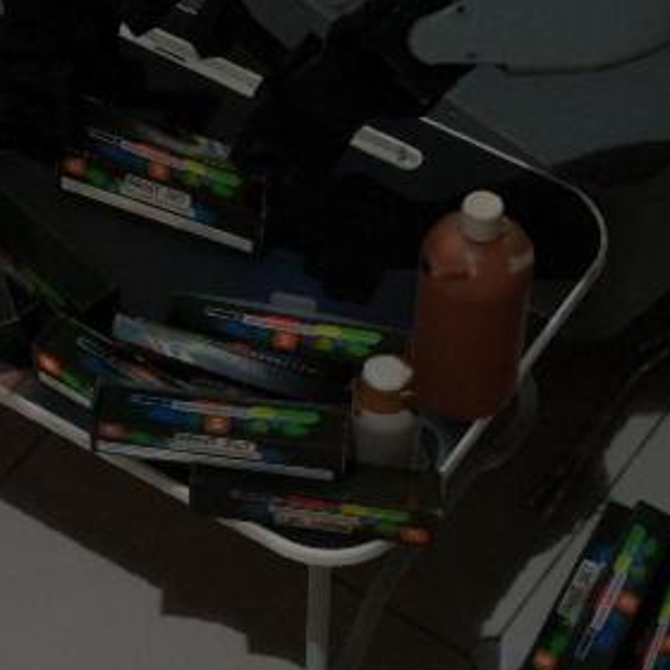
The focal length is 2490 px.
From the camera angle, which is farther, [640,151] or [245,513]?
[640,151]

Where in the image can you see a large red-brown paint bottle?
[496,293]

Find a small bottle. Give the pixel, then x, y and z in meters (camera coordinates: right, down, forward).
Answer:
(398, 417), at (0.042, 0.055, 1.675)

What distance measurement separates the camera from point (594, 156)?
6.459ft

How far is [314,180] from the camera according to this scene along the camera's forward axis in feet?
5.474

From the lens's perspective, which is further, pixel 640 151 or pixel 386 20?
pixel 640 151

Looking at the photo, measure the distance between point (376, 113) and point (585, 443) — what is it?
54.3 centimetres

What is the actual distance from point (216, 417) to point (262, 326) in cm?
12.2

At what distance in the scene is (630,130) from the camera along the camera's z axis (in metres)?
1.988

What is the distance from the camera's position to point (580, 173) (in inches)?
77.06

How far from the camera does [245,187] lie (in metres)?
1.823

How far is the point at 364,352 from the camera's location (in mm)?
1761

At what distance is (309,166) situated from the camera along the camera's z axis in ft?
5.480

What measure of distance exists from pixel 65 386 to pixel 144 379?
0.215 ft

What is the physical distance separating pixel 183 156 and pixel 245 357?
18.4cm

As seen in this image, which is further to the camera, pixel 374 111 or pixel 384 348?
pixel 384 348

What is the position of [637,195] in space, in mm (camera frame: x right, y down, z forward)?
(236, -110, 1962)

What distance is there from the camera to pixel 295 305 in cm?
178.2

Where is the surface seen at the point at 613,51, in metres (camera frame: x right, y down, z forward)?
(0.175, -0.178, 1.577)
